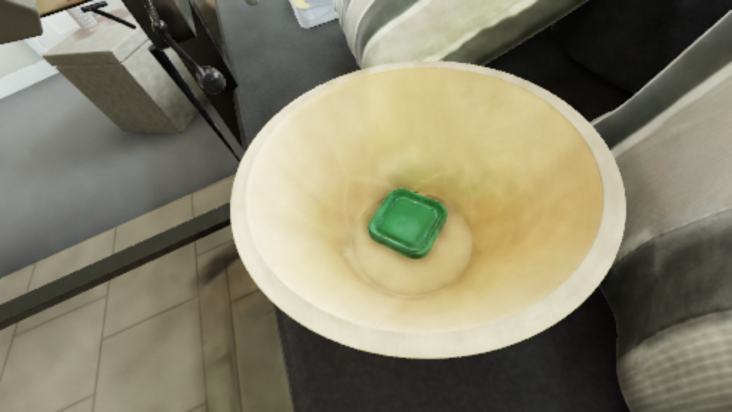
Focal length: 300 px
From the camera's point of view, is pixel column 326, row 128 or pixel column 248, row 179 farther away? Answer in a sentence.
=> The more distant is pixel column 326, row 128.
depth from camera for the bowl at pixel column 542, row 235
Tell me briefly.
=> Estimated at 26.3 cm.
Which one is farther, camera-wise: pixel column 622, row 170 or pixel column 648, row 369? Answer in a sentence.
=> It's pixel column 622, row 170.
Give the depth of pixel column 592, row 149 relative to the camera. Tell me briefly.
=> Around 23.9 cm.
Which one is less deep in the scene, pixel column 386, row 179 or pixel column 149, row 43? Tell me briefly.
=> Pixel column 386, row 179.
Find the distance between pixel column 326, row 128 and the bowl at pixel column 542, row 235. Tell me briefly.
=> 24.9 cm
How far is it from pixel column 648, row 369 over to pixel column 149, row 43? Tell me briefly.
=> Close to 164.3 cm.
I'm wondering how far pixel column 622, row 170 is from pixel column 386, row 179. Tell me briefly.
=> Somewhere around 24.2 cm.
